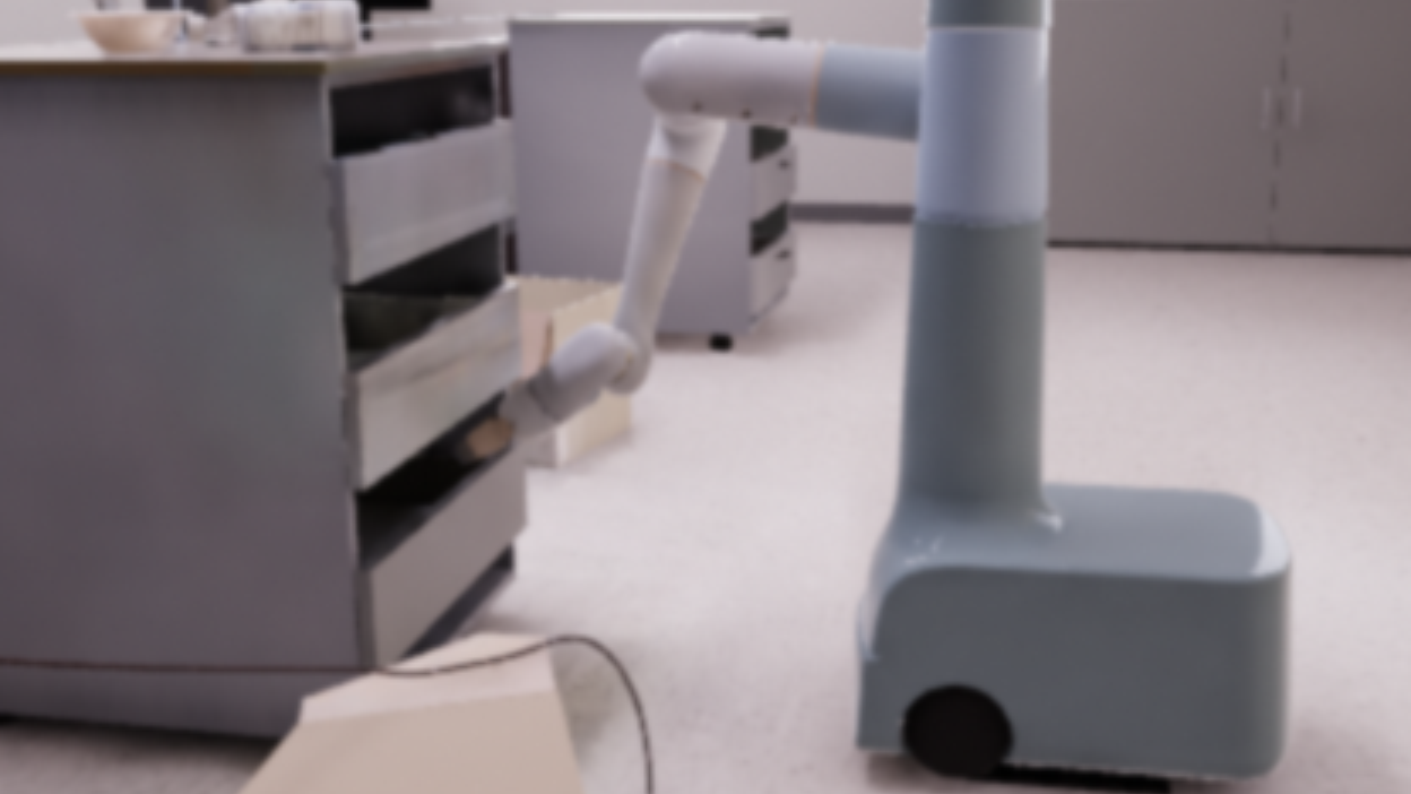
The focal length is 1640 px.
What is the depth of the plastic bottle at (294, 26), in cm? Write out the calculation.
Physical size ≈ 18.1 cm
Edges: (203, 31), (358, 23)
Size in the image = √((358 − 203)² + (31 − 23)²) = 155 px
Depth = focal length × physical size ÷ size in the image = 1640 × 18.1 ÷ 155 = 191.5 cm
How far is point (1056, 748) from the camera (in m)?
1.911
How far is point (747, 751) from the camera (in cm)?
207.1
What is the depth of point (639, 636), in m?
2.442
